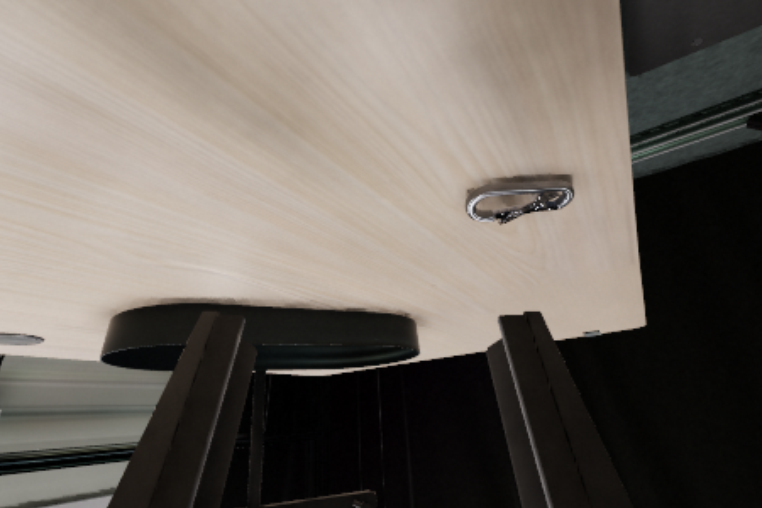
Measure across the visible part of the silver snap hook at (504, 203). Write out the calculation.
Real size ≈ 4.9 cm
Edges: (464, 205), (572, 201)
Size in the image = sqrt((572 - 464)^2 + (205 - 201)^2) = 108 px
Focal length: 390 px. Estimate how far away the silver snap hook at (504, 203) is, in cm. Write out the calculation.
Distance from the camera = focal length * real size / size in the image = 390 * 4.9 / 108 = 17.7 cm
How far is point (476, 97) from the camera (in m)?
0.13
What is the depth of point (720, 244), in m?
1.21
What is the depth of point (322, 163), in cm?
15.5
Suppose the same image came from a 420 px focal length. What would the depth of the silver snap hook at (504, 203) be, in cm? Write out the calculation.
Distance from the camera = focal length * real size / size in the image = 420 * 4.9 / 108 = 19.1 cm
